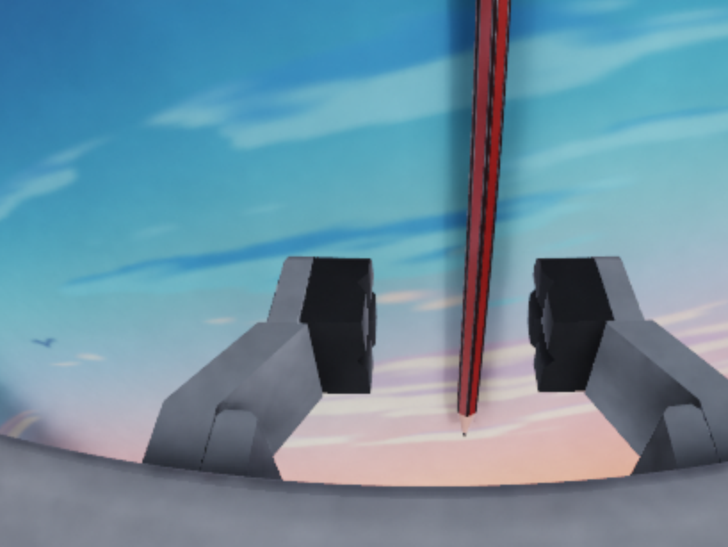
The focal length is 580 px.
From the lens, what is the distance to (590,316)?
3.19 inches

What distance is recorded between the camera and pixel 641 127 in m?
0.117

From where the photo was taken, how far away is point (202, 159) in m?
0.137

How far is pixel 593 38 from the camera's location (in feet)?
0.344

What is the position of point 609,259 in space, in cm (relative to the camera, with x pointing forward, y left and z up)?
(9.0, -4.1, 0.2)

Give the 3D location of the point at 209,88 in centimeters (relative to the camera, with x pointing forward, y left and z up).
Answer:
(12.3, 3.6, 4.1)

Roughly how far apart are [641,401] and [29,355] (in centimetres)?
22.4

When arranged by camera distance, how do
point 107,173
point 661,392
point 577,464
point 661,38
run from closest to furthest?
point 661,392, point 661,38, point 107,173, point 577,464

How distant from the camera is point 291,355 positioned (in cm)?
8.4

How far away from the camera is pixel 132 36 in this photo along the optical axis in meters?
0.116

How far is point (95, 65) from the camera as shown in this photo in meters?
0.122

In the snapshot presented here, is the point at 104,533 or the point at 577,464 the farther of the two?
the point at 577,464

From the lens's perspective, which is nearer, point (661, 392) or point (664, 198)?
point (661, 392)

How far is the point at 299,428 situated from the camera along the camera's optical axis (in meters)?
0.214

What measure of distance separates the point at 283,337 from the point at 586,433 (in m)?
0.161

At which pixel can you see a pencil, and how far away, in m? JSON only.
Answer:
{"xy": [483, 139], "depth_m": 0.117}

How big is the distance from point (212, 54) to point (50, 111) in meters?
0.051
